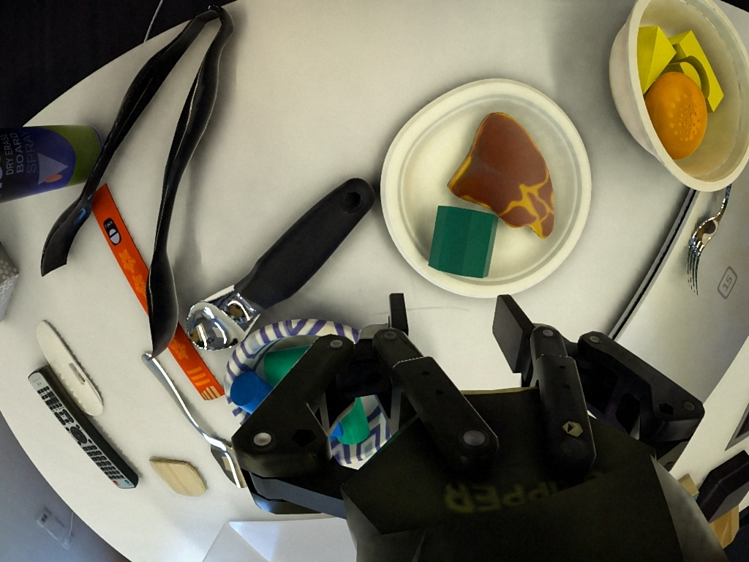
How far are the gripper fingertips from the green block at pixel <469, 244>?
Options: 3.1 inches | 2.1 inches
2.1 inches
For this frame, decide whether the end effector is aligned with the toy steak at pixel <509, 187> to within 2 inches.
Options: Yes | No
No
Determine which is closer to the fingertips between the black handled utensil at pixel <269, 284> and the orange strip at pixel <129, 255>.
Options: the orange strip | the black handled utensil
the black handled utensil
the small beige wooden block at pixel <186, 481> relative to the jaws, all three axes please
Options: left by 10.6 inches, then up by 11.2 inches, then forward by 3.1 inches | left by 10.6 inches, then down by 11.2 inches, then forward by 3.1 inches | right by 10.6 inches, then down by 11.2 inches, then forward by 3.1 inches | right by 10.6 inches, then up by 11.2 inches, then forward by 3.1 inches
left by 10.6 inches, then down by 11.2 inches, then forward by 3.1 inches
How far must you still advance to be level with the toy steak at pixel <509, 187>?
Options: 5.1 inches | 1.7 inches | 3.0 inches
3.0 inches
